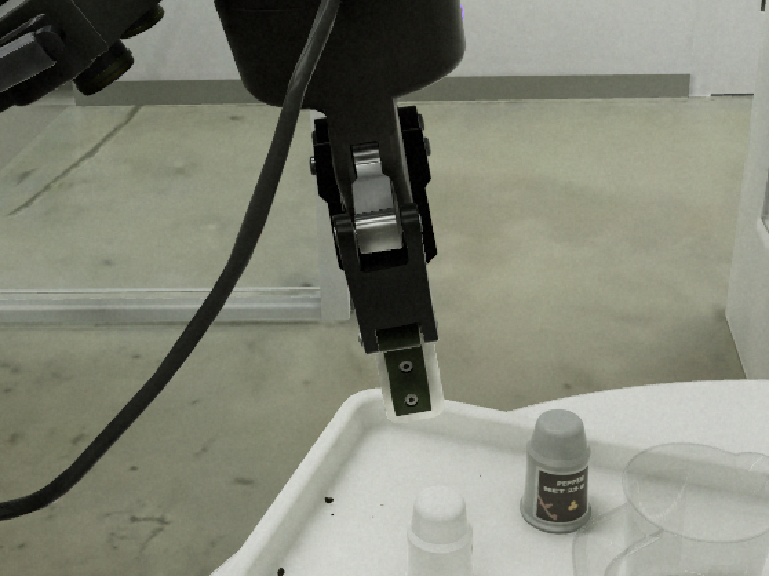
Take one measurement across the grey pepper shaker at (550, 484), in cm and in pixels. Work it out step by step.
Actual size ~ 3.9 cm
Edge pixels: (525, 482), (588, 487)
Apparent size = sqrt((588 - 525)**2 + (487 - 482)**2) = 63 px
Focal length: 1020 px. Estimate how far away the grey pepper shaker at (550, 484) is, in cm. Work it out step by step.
Depth = focal length * actual size / apparent size = 1020 * 3.9 / 63 = 63.1 cm
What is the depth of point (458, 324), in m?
2.341
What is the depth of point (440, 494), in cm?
55.8
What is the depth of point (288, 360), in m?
2.211
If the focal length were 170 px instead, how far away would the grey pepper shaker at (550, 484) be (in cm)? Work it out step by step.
Depth = focal length * actual size / apparent size = 170 * 3.9 / 63 = 10.5 cm
